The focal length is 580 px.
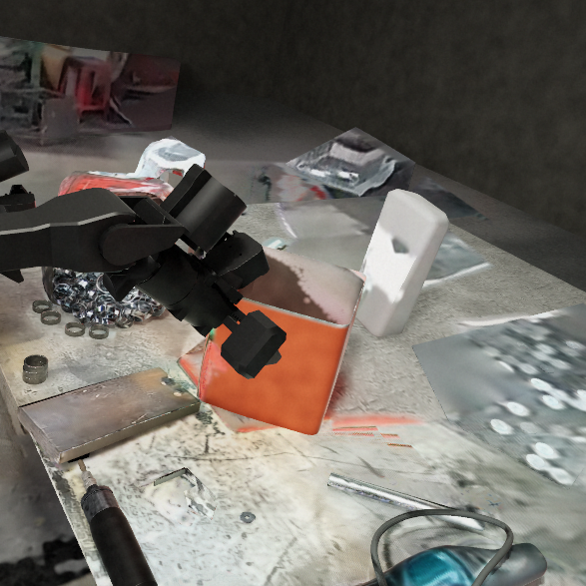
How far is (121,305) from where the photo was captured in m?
1.201

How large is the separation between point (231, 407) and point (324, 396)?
0.555ft

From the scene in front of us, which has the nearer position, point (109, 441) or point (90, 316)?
point (109, 441)

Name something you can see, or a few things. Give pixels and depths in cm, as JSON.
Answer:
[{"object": "metal bracket", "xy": [207, 503], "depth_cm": 82.9}, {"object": "steel pipe", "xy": [396, 499], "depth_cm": 89.7}, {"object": "white container", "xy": [409, 226], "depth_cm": 129.0}, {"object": "grey rectangular sheet", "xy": [564, 357], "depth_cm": 150.3}, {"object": "brownish rectangular plate", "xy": [114, 405], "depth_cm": 93.1}]

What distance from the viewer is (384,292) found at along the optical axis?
1.352 metres

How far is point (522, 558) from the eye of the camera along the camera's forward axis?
80.0cm

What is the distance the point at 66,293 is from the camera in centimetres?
123.9

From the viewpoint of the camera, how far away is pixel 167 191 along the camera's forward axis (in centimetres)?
124.2

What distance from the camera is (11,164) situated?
0.877 metres

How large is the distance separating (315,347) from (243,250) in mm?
363

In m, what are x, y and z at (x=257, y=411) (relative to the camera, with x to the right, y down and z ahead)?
(-0.062, 0.206, 1.014)

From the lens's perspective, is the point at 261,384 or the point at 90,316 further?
the point at 90,316

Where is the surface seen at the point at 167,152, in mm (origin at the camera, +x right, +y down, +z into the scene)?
(-334, -373, 1555)

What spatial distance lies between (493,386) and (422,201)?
0.443 m

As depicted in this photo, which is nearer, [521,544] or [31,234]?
[31,234]

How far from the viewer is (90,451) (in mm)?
854

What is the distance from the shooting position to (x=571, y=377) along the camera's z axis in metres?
1.413

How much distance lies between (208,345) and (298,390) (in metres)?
0.171
